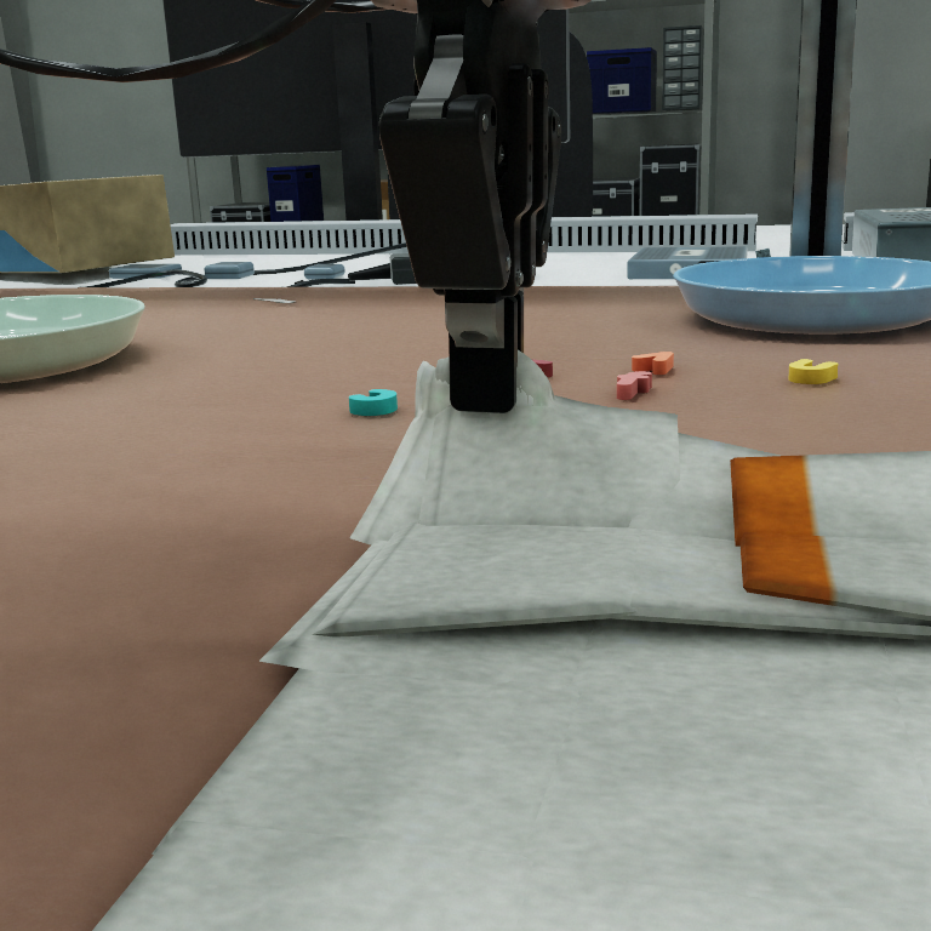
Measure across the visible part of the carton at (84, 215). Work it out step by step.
Physical span: about 9.9 cm
Edges: (82, 179), (87, 268)
Span in the image = sqrt((87 - 82)^2 + (268 - 179)^2) = 89 px
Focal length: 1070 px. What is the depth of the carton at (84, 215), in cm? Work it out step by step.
Distance from the camera = focal length * physical span / span in the image = 1070 * 9.9 / 89 = 119.0 cm
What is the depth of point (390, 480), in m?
0.359
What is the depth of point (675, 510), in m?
0.328
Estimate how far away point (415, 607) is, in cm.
28.8
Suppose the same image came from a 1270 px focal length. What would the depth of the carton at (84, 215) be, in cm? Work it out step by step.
Distance from the camera = focal length * physical span / span in the image = 1270 * 9.9 / 89 = 141.3 cm
